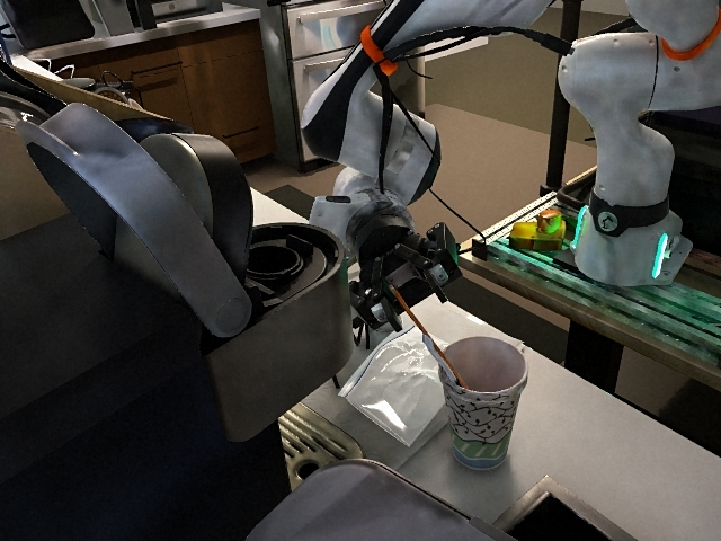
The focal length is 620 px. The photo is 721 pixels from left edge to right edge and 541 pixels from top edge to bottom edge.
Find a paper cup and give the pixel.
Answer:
(492, 431)

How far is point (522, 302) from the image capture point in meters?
2.37

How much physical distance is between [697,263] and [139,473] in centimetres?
104.0

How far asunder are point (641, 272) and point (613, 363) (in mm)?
221

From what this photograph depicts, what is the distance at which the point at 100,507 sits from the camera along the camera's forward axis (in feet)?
1.21

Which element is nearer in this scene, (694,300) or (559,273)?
(694,300)

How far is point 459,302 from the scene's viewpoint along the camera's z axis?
2385 mm

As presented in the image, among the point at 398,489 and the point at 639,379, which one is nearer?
the point at 398,489

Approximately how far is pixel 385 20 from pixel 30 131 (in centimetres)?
45.2

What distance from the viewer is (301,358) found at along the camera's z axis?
0.46 m

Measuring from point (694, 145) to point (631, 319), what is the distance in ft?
1.22

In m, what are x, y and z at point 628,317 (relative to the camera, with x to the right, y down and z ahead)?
(0.441, 0.077, 1.016)

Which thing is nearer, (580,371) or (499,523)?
(499,523)

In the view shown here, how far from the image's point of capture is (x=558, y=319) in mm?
2264

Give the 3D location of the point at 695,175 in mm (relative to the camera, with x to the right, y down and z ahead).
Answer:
(574, -163, 1056)

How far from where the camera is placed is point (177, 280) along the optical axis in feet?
1.16

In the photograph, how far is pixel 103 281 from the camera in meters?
0.41

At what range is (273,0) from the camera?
1135 millimetres
